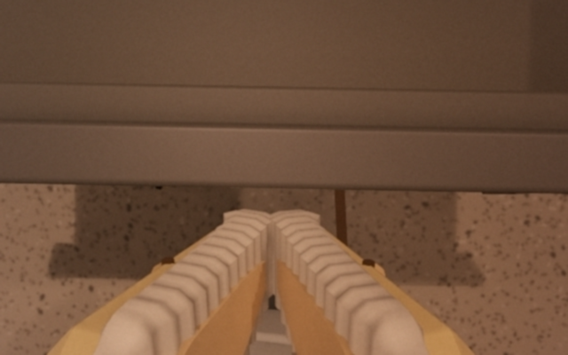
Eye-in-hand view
hey which is further back, pixel <205, 254> or pixel <290, 77> Answer: pixel <290, 77>
I need to know: is pixel <382, 305> over 4 centimetres from the camera? Reply YES or NO. Answer: YES
In this image, which is closer: pixel <446, 291> or pixel <159, 344>? Answer: pixel <159, 344>
